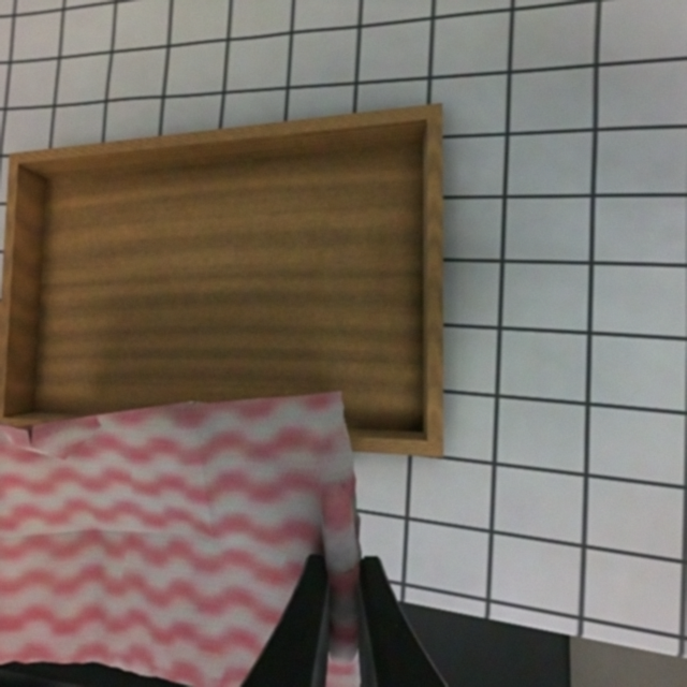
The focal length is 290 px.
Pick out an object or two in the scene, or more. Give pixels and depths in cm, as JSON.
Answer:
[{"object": "wooden tray wall", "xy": [22, 333], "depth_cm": 20.0}]

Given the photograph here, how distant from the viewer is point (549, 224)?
0.552 ft

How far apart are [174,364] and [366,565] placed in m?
0.17

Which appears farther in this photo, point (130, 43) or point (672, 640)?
point (130, 43)

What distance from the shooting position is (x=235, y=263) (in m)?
0.19

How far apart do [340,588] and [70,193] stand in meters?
0.30

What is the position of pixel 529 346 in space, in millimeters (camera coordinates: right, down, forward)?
(109, 2, 167)

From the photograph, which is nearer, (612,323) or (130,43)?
(612,323)

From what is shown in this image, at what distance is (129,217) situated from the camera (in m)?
0.20

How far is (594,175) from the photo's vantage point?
0.17 m

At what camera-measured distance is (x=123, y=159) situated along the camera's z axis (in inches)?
7.57

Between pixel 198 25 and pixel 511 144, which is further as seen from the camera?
pixel 198 25

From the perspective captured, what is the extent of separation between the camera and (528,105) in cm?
17.3

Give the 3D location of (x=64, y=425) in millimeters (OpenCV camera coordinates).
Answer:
(-96, 28, 99)

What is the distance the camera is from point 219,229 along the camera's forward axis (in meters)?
0.19

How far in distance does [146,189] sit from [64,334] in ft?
0.39

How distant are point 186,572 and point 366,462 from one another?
0.10 metres

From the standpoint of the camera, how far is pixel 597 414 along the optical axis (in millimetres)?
160
